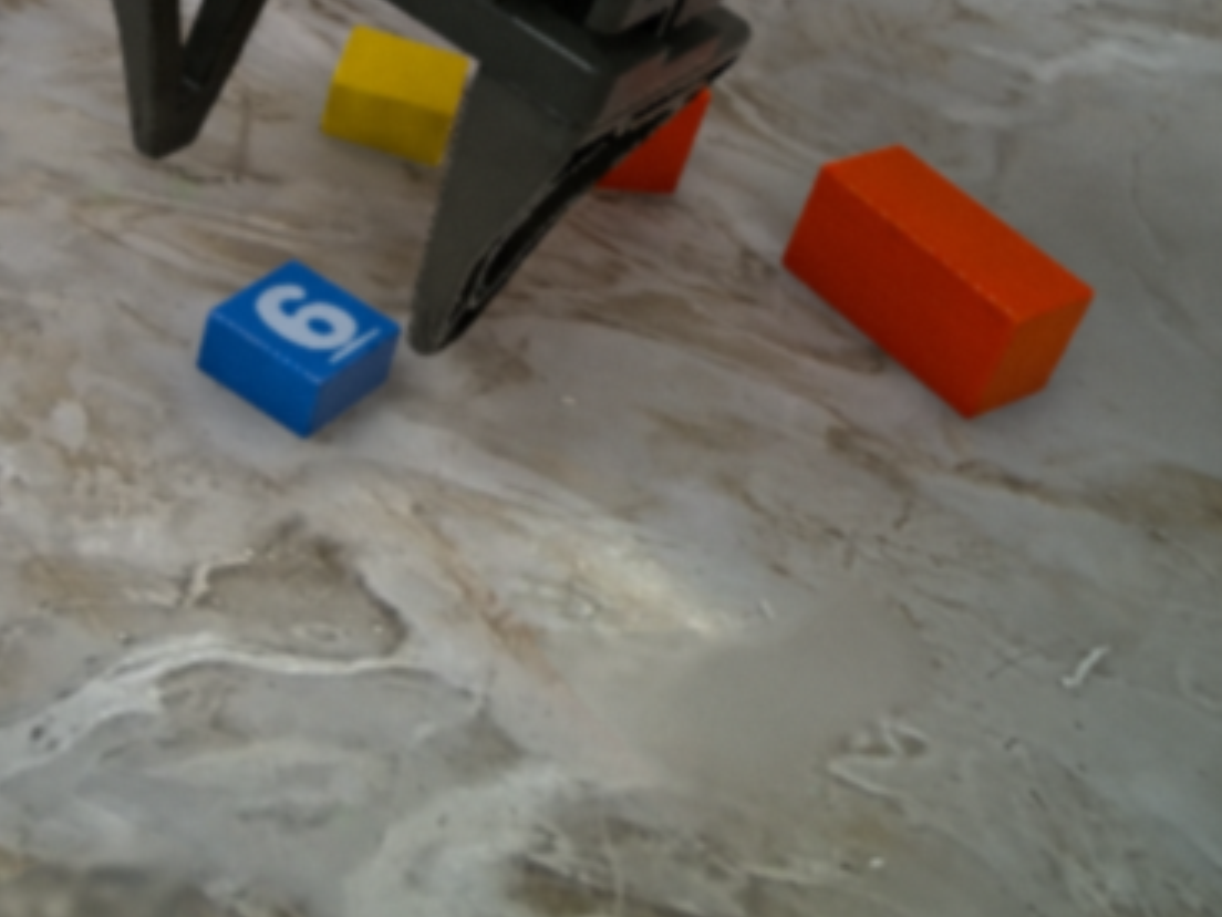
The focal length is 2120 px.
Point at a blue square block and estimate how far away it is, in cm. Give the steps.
Location: (270, 363)
Edge pixels: (227, 299), (368, 393)
Size in the image = sqrt((368 - 227)^2 + (393 - 299)^2) = 169 px
True size ≈ 3.3 cm
Depth = focal length * true size / size in the image = 2120 * 3.3 / 169 = 41.4 cm
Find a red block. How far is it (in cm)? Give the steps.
Location: (977, 307)
Edge pixels: (810, 187), (1052, 372)
Size in the image = sqrt((1052 - 810)^2 + (372 - 187)^2) = 305 px
True size ≈ 6.6 cm
Depth = focal length * true size / size in the image = 2120 * 6.6 / 305 = 45.9 cm
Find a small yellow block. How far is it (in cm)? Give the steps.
Location: (373, 88)
Edge pixels: (332, 76), (454, 113)
Size in the image = sqrt((454 - 332)^2 + (113 - 76)^2) = 127 px
True size ≈ 2.9 cm
Depth = focal length * true size / size in the image = 2120 * 2.9 / 127 = 48.4 cm
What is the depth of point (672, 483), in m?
0.416
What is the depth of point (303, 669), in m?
0.354
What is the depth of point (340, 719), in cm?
34.7
